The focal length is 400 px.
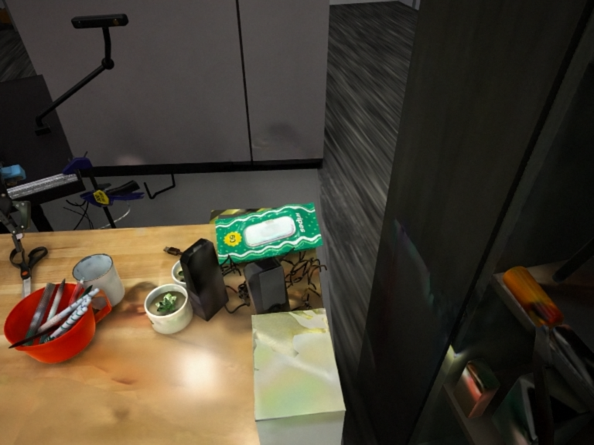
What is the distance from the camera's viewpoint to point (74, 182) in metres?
1.24

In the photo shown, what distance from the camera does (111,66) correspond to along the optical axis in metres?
1.46

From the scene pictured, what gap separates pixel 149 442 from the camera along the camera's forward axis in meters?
0.61

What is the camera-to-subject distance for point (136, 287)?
854 mm

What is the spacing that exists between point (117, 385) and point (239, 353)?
0.21 meters

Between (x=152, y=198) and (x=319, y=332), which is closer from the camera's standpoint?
(x=319, y=332)

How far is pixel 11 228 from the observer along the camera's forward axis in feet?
2.70

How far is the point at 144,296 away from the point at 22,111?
1319mm

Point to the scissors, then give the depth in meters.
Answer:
[25, 291], 0.839 meters

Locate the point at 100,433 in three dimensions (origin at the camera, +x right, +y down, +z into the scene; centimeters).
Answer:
(-30.9, 33.3, 62.4)

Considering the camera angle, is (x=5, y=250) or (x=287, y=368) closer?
(x=287, y=368)

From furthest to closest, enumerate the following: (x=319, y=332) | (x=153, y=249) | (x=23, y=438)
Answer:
(x=153, y=249) > (x=23, y=438) > (x=319, y=332)

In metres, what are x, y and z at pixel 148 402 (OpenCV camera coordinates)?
(-0.248, 0.301, 0.661)

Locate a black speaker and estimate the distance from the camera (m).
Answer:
(209, 293), 0.757 m

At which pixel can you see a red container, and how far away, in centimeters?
[85,327], 71.2 centimeters

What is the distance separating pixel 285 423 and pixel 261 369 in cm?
7.4

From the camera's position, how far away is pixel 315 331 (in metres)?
0.58

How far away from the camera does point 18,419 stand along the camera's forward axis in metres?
0.64

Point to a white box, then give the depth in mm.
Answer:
[297,354], 552 mm

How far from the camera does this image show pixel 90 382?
0.69 m

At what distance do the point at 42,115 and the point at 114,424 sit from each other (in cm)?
127.8

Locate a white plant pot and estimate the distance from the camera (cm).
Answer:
(172, 299), 77.0 cm
